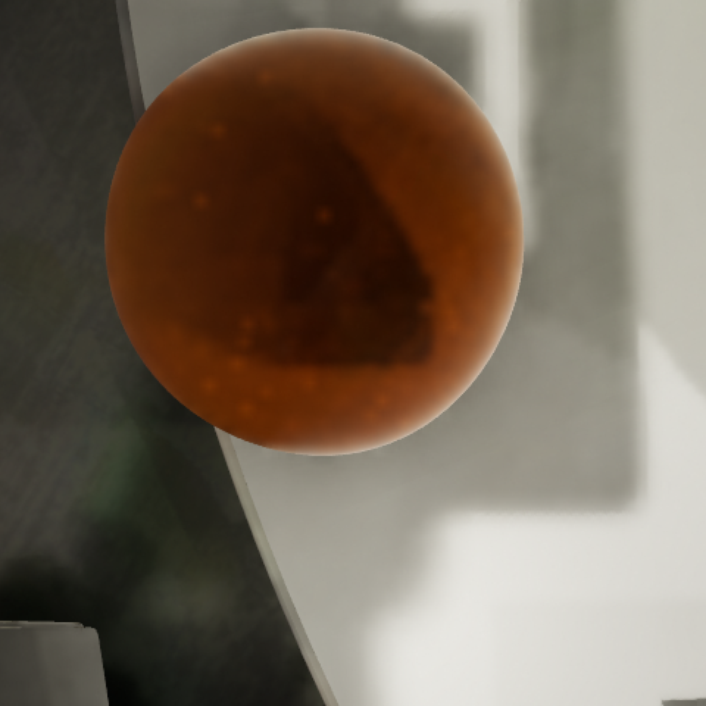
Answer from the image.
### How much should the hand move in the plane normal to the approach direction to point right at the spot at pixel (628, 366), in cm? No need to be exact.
Move the gripper 4 centimeters right and 3 centimeters down.

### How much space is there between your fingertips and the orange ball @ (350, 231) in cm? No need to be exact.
It measures 7 centimeters.

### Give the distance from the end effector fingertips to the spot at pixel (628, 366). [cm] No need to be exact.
About 13 centimeters straight-line.

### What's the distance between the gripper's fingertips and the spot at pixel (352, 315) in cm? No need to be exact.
Distance is 6 centimeters.

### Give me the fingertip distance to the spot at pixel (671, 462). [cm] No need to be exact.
Approximately 13 centimeters.

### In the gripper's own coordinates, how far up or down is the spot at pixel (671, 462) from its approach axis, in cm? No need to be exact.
It's 5 centimeters down.

